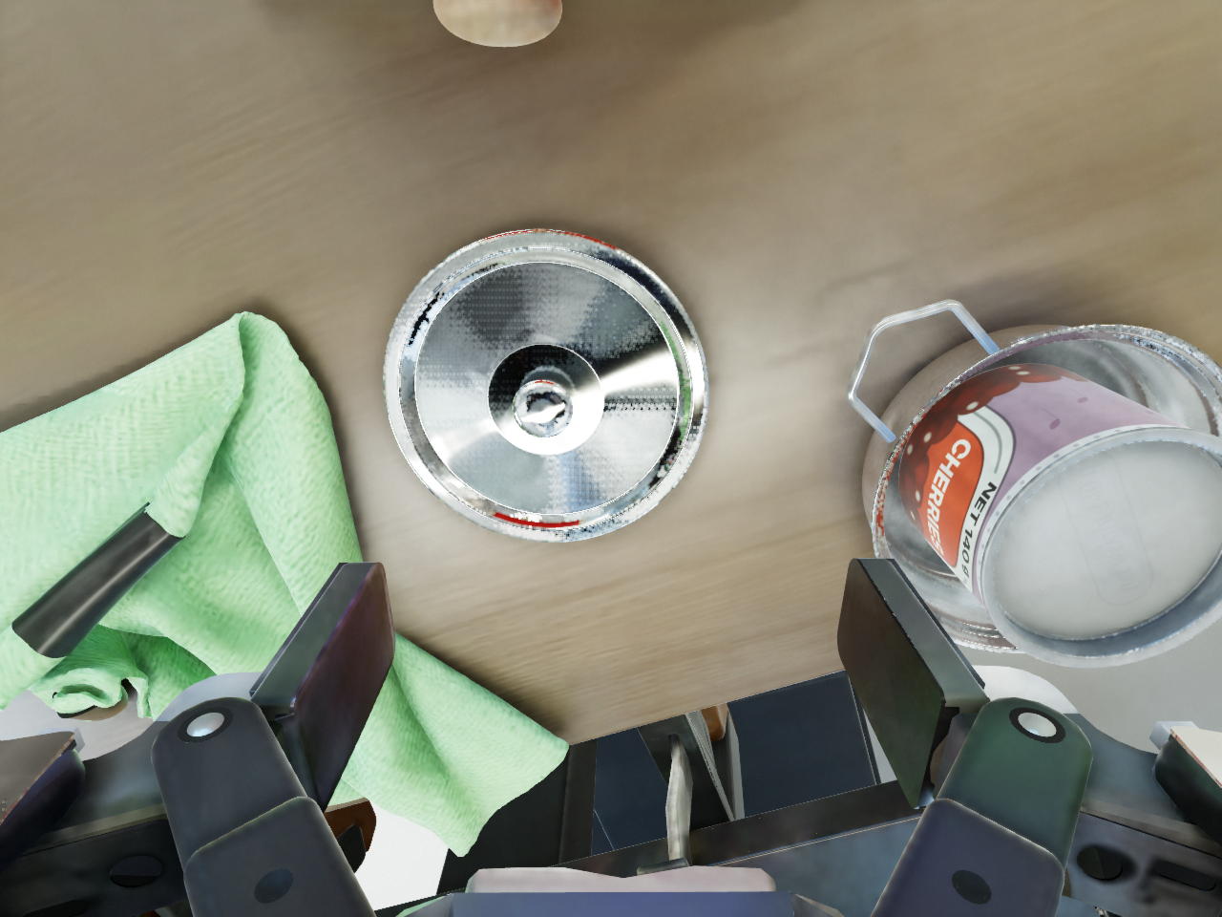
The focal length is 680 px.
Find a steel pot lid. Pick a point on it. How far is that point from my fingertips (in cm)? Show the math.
Where the fingertips would meet: pixel (616, 567), depth ~ 13.9 cm
Steel pot lid: pixel (569, 368), depth ~ 20.1 cm
Ahead = object depth - fingertip depth = 20.1 - 13.9 = 6.2 cm
Right of the fingertips ~ -1.3 cm
Down from the fingertips ~ -4.9 cm
Total distance = sqrt(ahead**2 + right**2 + down**2) = sqrt(6.2**2 + (-1.3)**2 + (-4.9)**2) = 8.0 cm
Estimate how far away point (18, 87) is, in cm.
17.9
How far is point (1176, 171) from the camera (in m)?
0.181
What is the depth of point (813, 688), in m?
0.804
